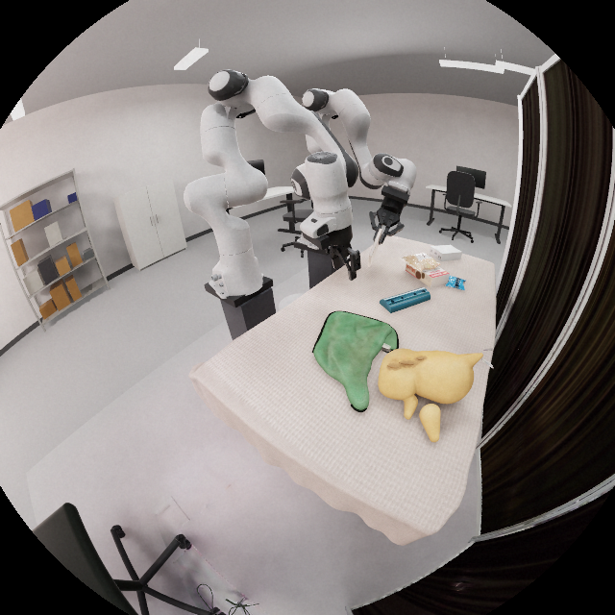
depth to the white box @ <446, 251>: 0.972 meters
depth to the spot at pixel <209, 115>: 0.519 meters
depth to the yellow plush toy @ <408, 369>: 0.420 meters
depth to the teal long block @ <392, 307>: 0.680 meters
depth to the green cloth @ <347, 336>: 0.591 meters
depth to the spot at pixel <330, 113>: 0.783 meters
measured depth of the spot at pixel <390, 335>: 0.593 meters
